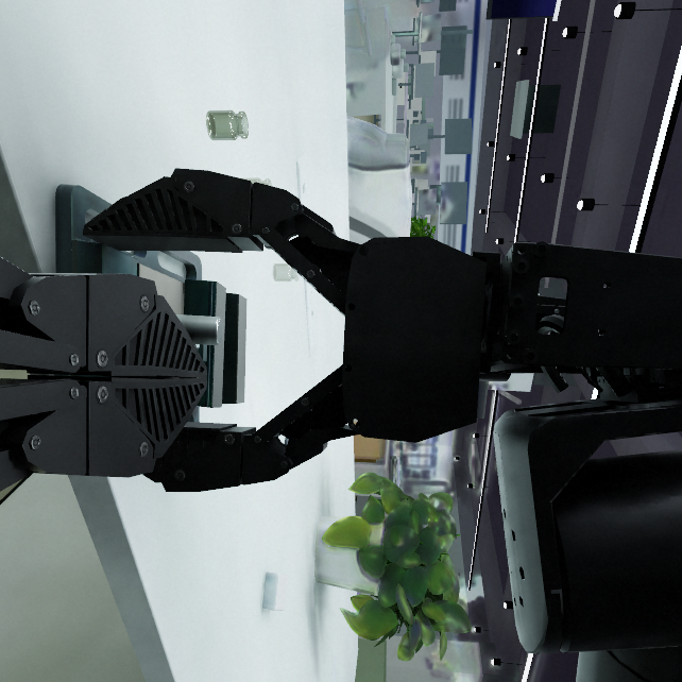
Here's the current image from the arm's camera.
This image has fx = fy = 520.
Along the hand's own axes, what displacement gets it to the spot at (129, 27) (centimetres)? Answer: left by 6.7 cm; up by 20.1 cm; forward by 9.7 cm
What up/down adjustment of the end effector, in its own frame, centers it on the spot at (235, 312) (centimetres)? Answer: up by 4.6 cm
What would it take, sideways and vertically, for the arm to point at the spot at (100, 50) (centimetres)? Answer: left by 6.9 cm; up by 17.1 cm
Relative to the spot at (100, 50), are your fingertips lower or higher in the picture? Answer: lower
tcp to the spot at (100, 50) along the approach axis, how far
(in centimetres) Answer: about 6.9 cm
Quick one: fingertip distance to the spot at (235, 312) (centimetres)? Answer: about 17.1 cm
